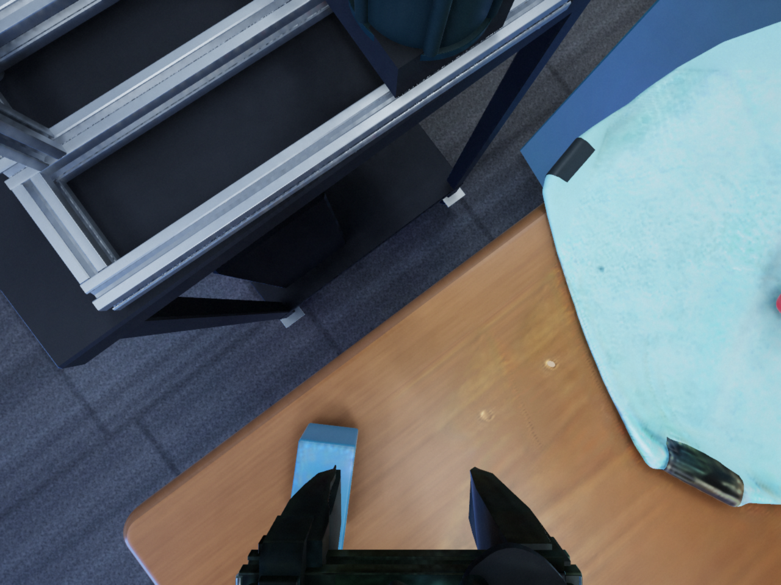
which closer to hand, pixel x=165, y=182 or pixel x=595, y=397 ... pixel x=595, y=397
gripper line to pixel x=87, y=284, vertical (wrist cam) (millimeters; positive means up) ... 95
pixel x=87, y=284 horizontal side vs hand ... left
forward reach from the gripper tips to pixel x=87, y=284 (millimeters) ... 62
